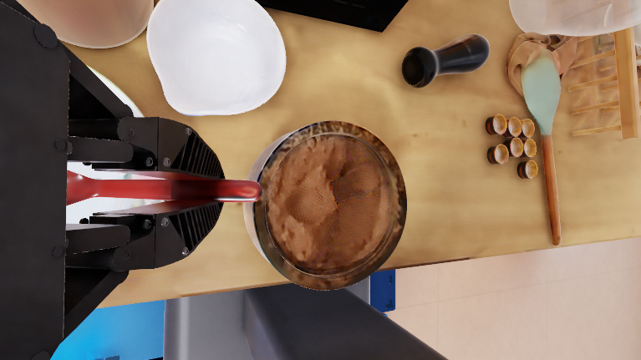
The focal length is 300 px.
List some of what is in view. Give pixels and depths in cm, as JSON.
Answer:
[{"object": "wooden dish rack", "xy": [628, 119], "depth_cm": 45.1}, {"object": "red spoon", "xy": [245, 190], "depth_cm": 17.4}, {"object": "mint spatula", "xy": [536, 85], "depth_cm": 46.9}, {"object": "small white spouted bowl", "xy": [204, 40], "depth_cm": 28.6}, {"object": "black pestle", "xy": [419, 75], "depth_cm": 35.2}]

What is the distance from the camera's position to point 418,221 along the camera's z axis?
390mm

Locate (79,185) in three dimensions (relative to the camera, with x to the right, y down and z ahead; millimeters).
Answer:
(-137, 3, 169)

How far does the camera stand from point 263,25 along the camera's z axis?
286mm

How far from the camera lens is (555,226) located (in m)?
0.486

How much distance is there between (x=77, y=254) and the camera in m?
0.101

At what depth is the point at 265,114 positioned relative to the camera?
12.36 inches

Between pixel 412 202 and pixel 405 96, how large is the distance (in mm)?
138

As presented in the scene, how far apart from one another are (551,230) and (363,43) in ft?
1.424

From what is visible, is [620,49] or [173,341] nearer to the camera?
[620,49]

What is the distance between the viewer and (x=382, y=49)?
0.371 meters

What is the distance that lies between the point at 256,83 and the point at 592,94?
0.622m

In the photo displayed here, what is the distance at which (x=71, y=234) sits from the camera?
0.277ft

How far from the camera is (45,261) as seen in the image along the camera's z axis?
0.065m

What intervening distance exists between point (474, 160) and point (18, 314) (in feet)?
1.541

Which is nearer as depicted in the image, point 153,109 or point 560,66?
point 153,109

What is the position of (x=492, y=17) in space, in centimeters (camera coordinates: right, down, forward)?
(25.9, -24.5, 44.8)

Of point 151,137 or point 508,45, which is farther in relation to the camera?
point 508,45
